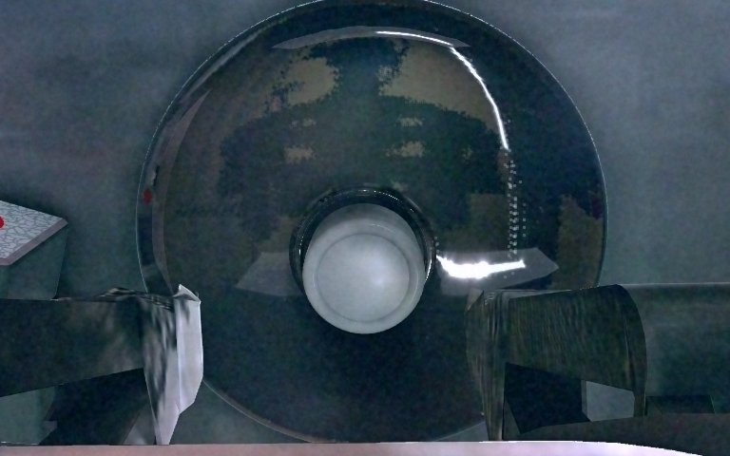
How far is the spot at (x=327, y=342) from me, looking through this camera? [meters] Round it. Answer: 0.20 meters
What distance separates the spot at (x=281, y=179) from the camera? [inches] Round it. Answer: 7 inches
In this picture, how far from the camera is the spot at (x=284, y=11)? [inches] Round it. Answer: 7 inches
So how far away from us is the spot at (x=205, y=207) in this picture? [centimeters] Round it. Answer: 19 centimeters
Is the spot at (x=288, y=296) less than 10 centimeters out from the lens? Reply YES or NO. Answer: NO
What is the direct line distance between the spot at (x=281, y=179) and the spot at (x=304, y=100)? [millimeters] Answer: 19 millimeters
